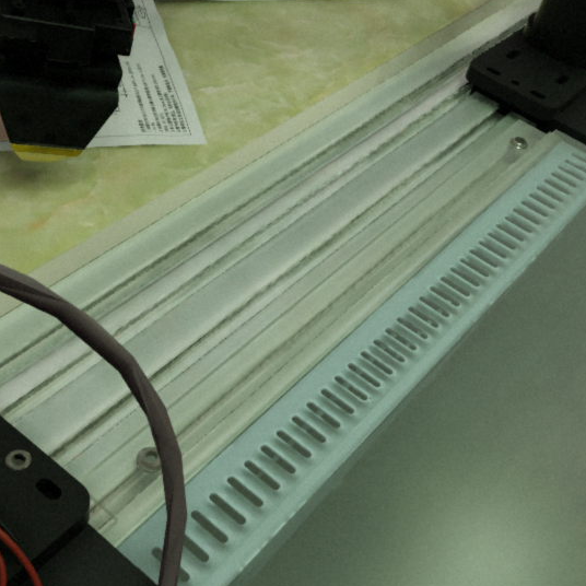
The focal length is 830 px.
excess range of the spot at pixel column 501, row 33 relative to the spot at pixel column 304, row 110 (mm) = 174
proximity winner the spot at pixel column 292, row 39 vs the spot at pixel column 6, row 147 = spot at pixel column 6, row 147
farther of the spot at pixel column 255, row 144 and the spot at pixel column 10, row 461 = spot at pixel column 255, row 144
Distance (the spot at pixel column 10, row 461, the spot at pixel column 292, row 39) (mm) = 399
the spot at pixel column 51, row 562 depth from viewpoint (mm) = 291
